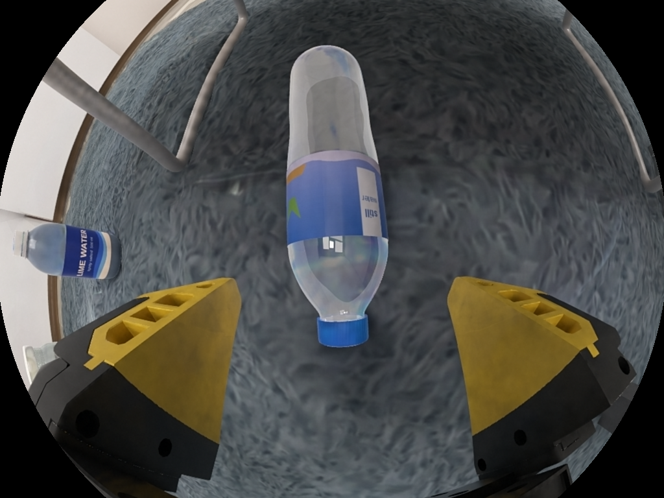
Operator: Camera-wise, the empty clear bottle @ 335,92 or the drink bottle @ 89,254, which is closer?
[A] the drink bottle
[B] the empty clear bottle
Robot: B
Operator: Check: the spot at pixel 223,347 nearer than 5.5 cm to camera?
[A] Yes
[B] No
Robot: B
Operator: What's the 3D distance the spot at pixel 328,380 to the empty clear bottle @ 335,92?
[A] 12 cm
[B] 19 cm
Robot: B
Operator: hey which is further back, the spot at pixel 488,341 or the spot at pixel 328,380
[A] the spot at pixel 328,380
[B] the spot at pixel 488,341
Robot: A
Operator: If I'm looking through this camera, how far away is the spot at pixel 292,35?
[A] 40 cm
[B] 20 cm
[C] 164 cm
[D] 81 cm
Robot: B
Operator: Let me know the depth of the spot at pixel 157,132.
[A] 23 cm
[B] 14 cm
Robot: A
